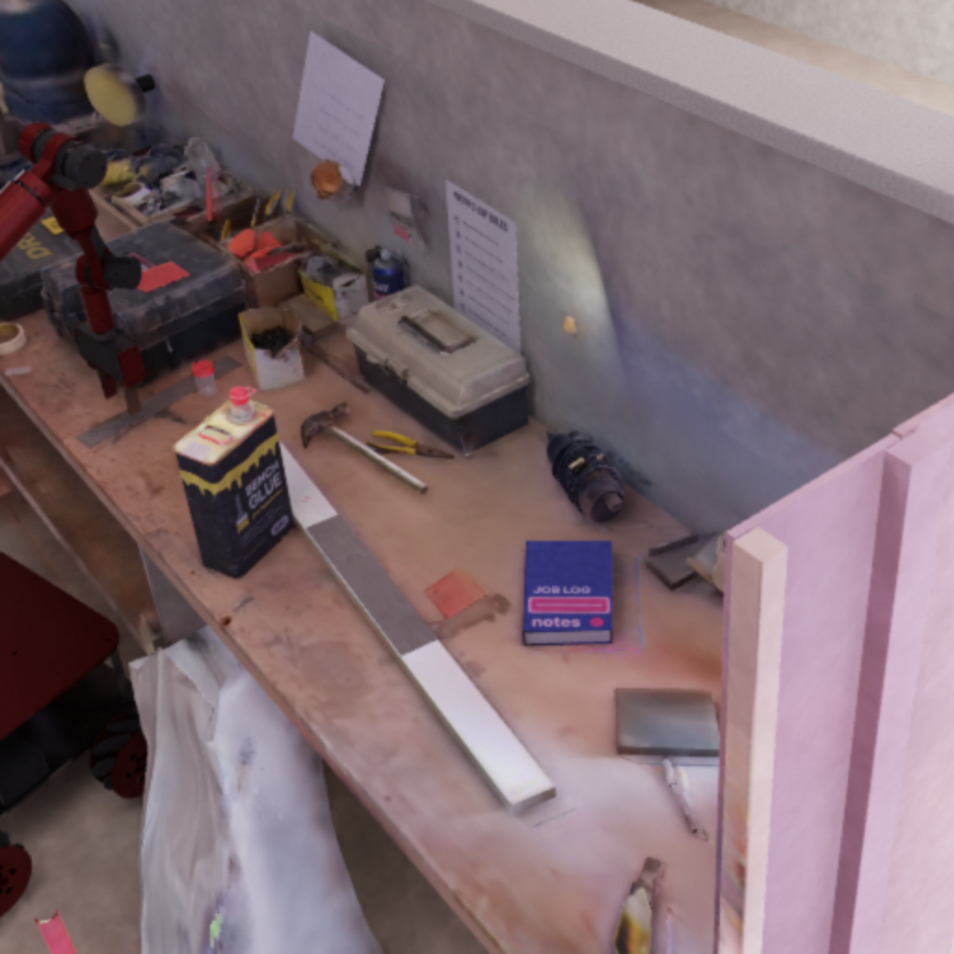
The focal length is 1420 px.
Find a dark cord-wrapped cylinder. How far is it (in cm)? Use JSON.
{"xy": [586, 473], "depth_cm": 239.2}
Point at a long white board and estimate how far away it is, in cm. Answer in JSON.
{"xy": [486, 742], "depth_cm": 201.8}
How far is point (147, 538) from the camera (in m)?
2.480
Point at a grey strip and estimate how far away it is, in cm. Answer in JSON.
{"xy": [101, 430], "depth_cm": 275.2}
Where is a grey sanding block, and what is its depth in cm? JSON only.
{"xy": [696, 728], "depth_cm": 201.2}
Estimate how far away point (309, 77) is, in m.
2.774
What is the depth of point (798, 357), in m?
1.981
